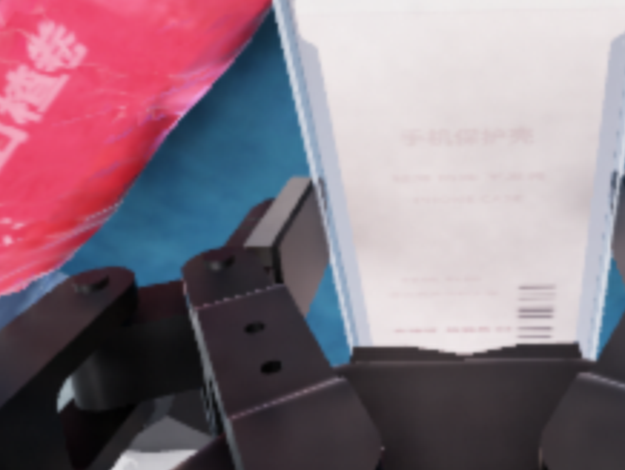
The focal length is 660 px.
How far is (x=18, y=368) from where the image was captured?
101 mm

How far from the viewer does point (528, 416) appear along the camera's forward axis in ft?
0.251

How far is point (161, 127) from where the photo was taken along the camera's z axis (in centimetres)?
20.9

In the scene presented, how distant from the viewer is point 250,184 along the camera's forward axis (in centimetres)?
27.6

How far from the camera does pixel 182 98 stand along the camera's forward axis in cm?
19.4

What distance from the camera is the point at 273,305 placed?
0.095m

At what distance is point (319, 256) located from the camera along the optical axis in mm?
154
